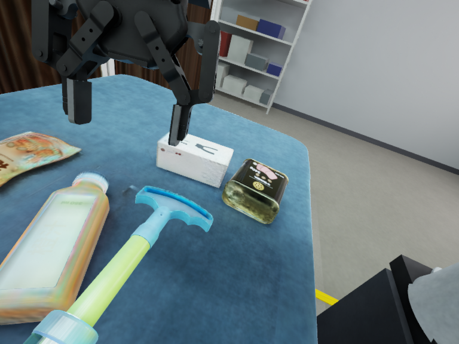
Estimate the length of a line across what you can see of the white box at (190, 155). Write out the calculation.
True span ≈ 12.9 cm
Endpoints: (157, 144), (227, 169)
Span in pixels = √((227 − 157)² + (169 − 144)²) = 74 px
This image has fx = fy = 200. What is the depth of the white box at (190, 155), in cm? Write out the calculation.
Depth = focal length × true span / span in pixels = 200 × 12.9 / 74 = 34.9 cm
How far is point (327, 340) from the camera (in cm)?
38.9
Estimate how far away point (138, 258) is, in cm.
14.7
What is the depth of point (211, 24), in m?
0.154
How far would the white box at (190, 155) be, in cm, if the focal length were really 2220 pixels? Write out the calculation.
Depth = focal length × true span / span in pixels = 2220 × 12.9 / 74 = 387.0 cm
